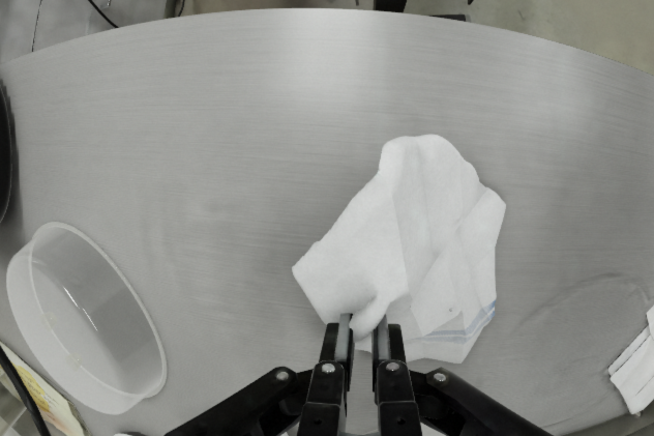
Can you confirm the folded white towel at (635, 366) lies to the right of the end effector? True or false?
true
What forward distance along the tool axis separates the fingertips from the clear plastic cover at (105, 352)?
Roughly 3.3 cm.
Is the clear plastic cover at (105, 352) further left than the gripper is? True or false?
true
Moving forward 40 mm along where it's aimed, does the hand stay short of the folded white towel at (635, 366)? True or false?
true
